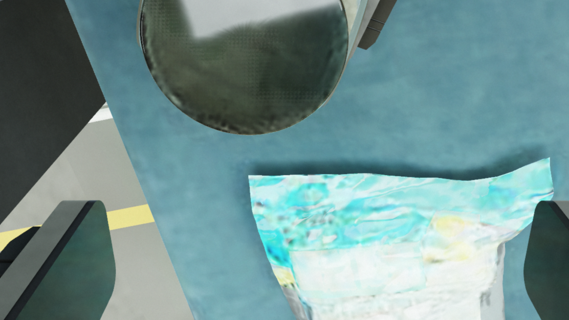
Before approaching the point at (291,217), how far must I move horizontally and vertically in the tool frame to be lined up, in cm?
1.2 cm left and 10.9 cm down
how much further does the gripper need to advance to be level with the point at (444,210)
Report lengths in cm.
17.5 cm
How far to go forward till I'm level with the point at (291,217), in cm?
17.7 cm
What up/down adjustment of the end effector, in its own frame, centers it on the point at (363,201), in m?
0.100 m down
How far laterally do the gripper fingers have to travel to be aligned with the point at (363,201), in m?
0.030 m right
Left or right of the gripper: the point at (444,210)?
right
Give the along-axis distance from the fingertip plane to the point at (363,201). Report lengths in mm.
179 mm
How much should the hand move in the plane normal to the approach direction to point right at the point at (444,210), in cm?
7.6 cm right and 10.3 cm down
